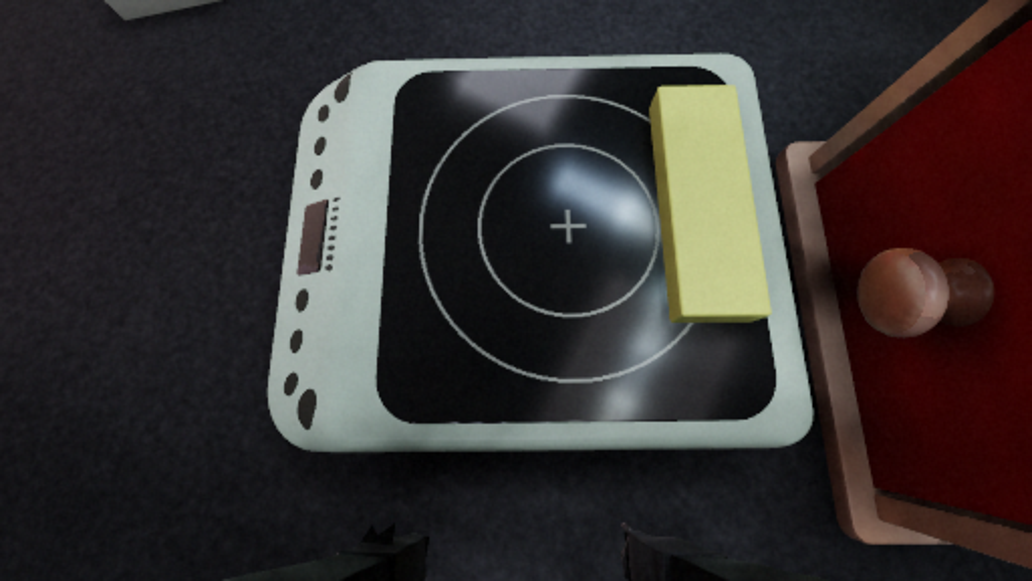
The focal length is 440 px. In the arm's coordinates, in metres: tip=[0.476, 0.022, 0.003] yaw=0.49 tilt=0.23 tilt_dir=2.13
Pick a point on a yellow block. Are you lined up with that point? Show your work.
Yellow block: pixel (686, 120)
Where the gripper would land: (523, 513)
Gap right in the picture ≈ 0.053 m
Gap up in the picture ≈ 0.128 m
Picture right, in the arm's axes = (cos(yaw), sin(yaw)) = (cos(0.49), sin(0.49)) = (0.882, 0.471)
Picture up, in the arm's axes = (-sin(yaw), cos(yaw)) = (-0.471, 0.882)
Move = gap right × picture right + gap up × picture up = 0.053 × (0.882, 0.471) + 0.128 × (-0.471, 0.882) = (-0.014, 0.138) m
Target = tip + move = (0.476, 0.022) + (-0.014, 0.138) = (0.462, 0.160) m
Distance to move = √((-0.014)² + 0.138²) = 0.139 m
Lined up (within 0.02 m)? 0.139 ≥ 0.02, so no
